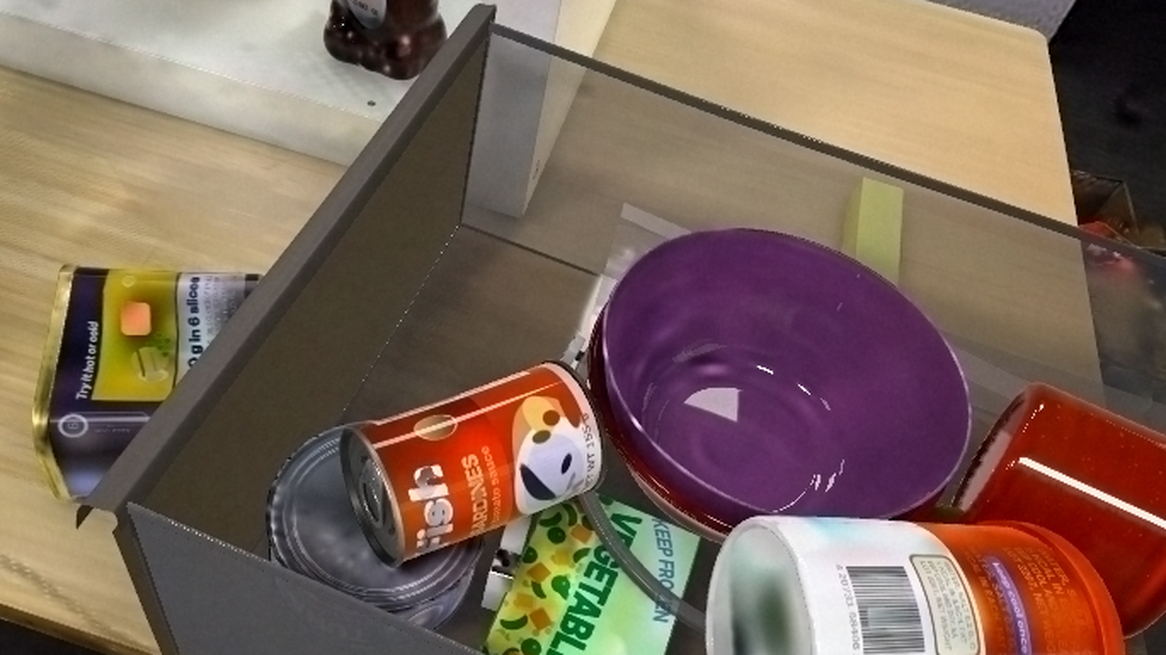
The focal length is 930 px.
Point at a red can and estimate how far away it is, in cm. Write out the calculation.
Location: (531, 426)
Edge pixels: (351, 505), (598, 408)
Apparent span = √((598 − 351)² + (505 − 408)²) = 265 px
Physical span ≈ 10.2 cm
Depth = focal length × physical span / apparent span = 930 × 10.2 / 265 = 35.8 cm
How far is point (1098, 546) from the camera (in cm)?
36.1
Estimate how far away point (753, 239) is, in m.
0.436
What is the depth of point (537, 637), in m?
0.351
